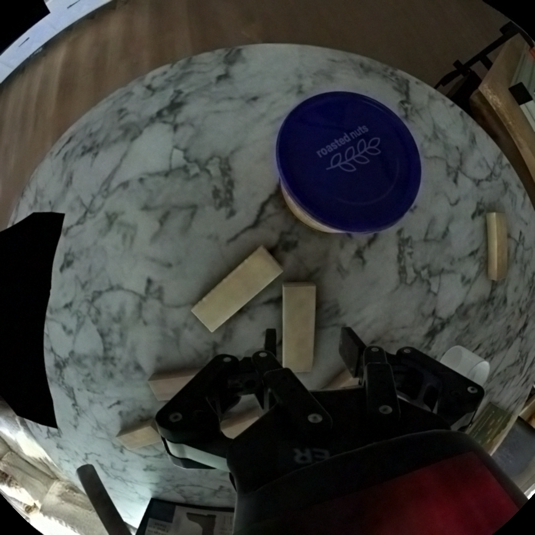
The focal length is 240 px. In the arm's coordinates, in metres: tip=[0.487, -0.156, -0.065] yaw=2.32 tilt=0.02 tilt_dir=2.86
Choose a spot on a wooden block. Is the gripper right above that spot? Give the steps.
Wooden block: at (299, 338)
Spot straight below the gripper: (304, 330)
Gap right in the image ≈ -0.004 m
Gap up in the image ≈ -0.006 m
Image right, in the arm's axes = (cos(yaw), sin(yaw)) = (cos(2.32), sin(2.32)) = (-0.681, 0.732)
Image up, in the arm's axes = (-sin(yaw), cos(yaw)) = (-0.732, -0.681)
Move = gap right · image right + gap up · image up = -0.004 · (-0.681, 0.732) + (-0.006) · (-0.732, -0.681) = (0.007, 0.001) m
Goal = tip + move = (0.487, -0.156) + (0.007, 0.001) = (0.494, -0.155) m
Length of the move = √(0.007² + 0.001²) = 0.007 m
Lined up (within 0.02 m)? 0.007 < 0.02, so yes
